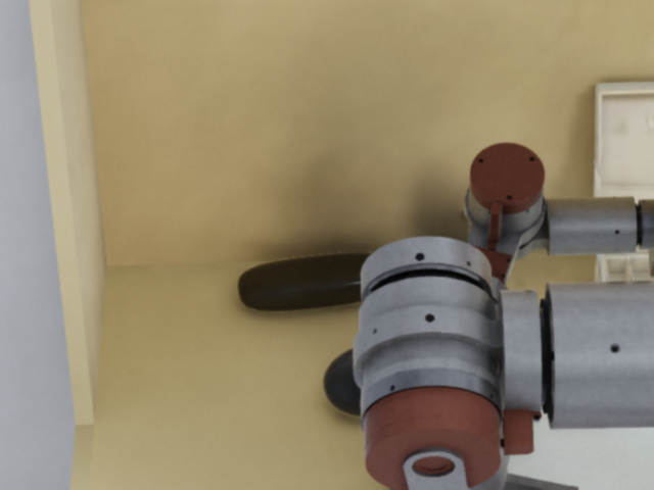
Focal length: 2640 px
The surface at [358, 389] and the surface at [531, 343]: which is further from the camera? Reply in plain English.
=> The more distant is the surface at [358, 389].
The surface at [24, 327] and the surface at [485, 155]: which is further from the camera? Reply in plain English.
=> The more distant is the surface at [24, 327].
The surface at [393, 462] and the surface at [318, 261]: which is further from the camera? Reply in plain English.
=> The more distant is the surface at [318, 261].
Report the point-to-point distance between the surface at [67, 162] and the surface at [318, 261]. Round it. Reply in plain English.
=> Somewhere around 0.4 metres.
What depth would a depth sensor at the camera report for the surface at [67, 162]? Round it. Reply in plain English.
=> 2.4 metres or so.
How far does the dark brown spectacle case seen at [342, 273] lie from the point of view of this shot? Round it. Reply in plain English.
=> Roughly 2.7 metres.
